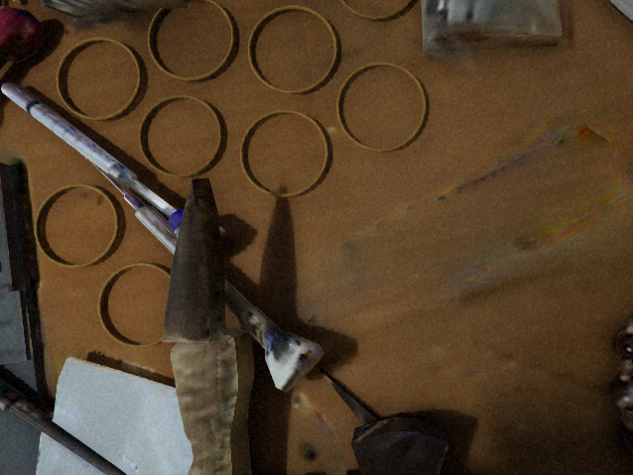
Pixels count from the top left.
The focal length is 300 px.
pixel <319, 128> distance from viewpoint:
4.5 inches
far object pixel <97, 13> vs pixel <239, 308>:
pixel <97, 13>
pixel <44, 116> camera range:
5.4 inches
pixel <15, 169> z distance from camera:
5.6 inches
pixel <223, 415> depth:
3.6 inches
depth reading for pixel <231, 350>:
3.7 inches
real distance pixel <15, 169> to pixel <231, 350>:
4.3 inches
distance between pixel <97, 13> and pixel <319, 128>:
3.6 inches
